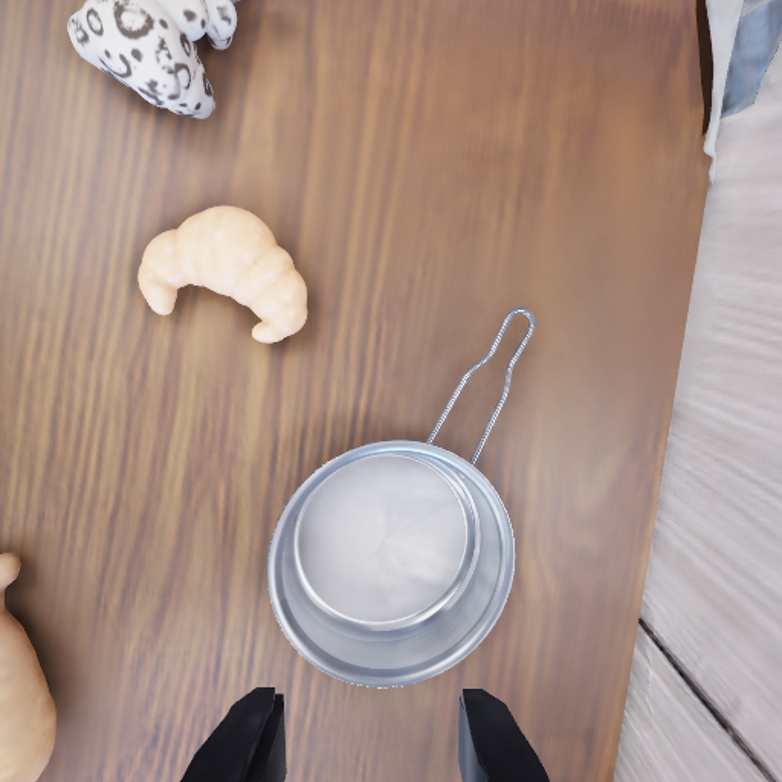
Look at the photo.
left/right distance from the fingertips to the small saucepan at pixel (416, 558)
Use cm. 1.8 cm to the right.
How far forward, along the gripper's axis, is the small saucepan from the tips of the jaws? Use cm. 7.6 cm.
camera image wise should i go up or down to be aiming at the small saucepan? Up.
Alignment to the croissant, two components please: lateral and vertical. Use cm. 5.3 cm to the left and 16.0 cm up.
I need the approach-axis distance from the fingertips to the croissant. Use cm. 3.2 cm.
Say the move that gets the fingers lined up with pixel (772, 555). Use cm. 15.0 cm to the right and 4.2 cm up.
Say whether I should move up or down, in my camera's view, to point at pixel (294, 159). Up.
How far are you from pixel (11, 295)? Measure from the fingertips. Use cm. 20.7 cm.
